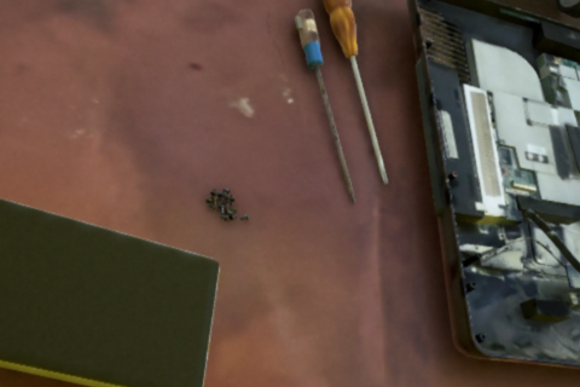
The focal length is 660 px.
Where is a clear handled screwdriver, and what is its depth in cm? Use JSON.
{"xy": [305, 27], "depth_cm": 57.6}
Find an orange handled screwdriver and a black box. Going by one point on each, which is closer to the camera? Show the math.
Orange handled screwdriver: pixel (337, 11), depth ≈ 59.3 cm
Black box: pixel (3, 286), depth ≈ 25.4 cm
Compare the depths: 25.4 < 59.3
Answer: black box
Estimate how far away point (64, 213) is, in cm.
44.4
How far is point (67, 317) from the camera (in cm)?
25.8
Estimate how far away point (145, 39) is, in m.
0.53
